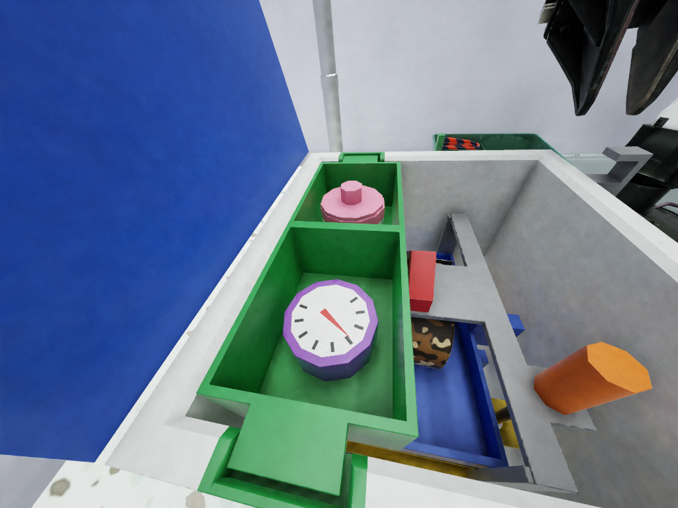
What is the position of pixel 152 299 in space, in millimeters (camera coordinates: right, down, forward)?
(-61, 15, 72)

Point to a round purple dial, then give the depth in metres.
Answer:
(331, 333), 0.103 metres

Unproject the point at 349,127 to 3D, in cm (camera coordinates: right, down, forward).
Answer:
(3.0, -37.3, 65.2)

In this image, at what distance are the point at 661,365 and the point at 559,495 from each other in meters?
0.107

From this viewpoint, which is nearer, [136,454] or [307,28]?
[136,454]

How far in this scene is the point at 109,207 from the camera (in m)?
0.063

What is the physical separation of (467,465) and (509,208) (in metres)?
0.197

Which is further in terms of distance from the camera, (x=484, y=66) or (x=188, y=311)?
(x=484, y=66)

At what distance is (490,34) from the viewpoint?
1.601 feet

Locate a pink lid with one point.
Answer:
(341,207)

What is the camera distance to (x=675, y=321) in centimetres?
8.6

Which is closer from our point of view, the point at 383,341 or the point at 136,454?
the point at 136,454

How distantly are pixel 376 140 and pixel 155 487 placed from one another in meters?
0.777

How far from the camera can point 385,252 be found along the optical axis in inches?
5.15

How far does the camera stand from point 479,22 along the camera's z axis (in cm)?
47.8

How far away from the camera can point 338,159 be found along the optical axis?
0.638ft

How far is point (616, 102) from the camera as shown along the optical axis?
0.535 m

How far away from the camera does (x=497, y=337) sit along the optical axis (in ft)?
0.401

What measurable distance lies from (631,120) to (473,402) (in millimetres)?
876
